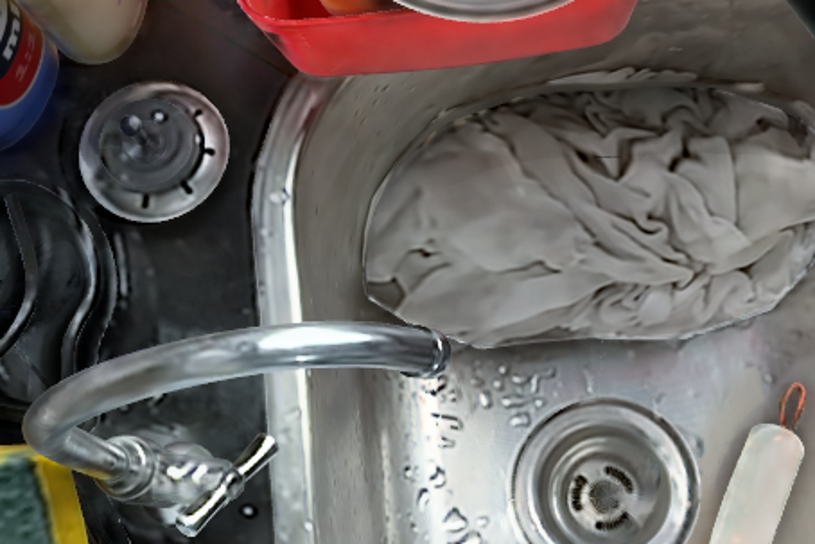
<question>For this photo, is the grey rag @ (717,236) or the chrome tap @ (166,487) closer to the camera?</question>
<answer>The chrome tap.</answer>
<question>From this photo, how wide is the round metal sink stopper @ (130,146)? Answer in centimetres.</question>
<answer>6.9 centimeters.</answer>
